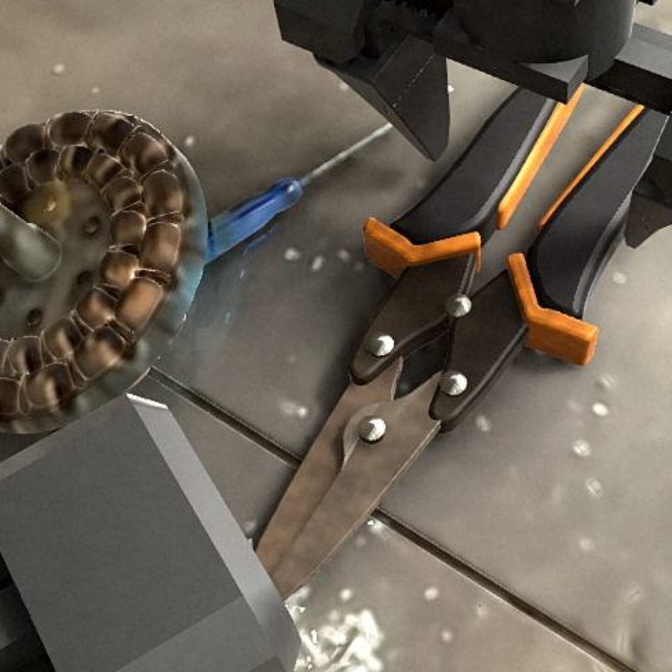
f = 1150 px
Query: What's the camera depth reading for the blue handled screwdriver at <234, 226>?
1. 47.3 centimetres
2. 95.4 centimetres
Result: 1
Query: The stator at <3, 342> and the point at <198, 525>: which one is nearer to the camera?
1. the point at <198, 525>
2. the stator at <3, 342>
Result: 1
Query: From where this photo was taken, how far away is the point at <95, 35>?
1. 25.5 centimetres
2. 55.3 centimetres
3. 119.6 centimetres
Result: 2
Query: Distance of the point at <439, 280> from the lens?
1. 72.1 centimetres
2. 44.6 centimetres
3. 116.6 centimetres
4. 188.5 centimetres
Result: 2
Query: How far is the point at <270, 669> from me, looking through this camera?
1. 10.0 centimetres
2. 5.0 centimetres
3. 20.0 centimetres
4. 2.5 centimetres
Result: 3
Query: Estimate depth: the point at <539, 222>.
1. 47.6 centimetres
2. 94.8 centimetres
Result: 1
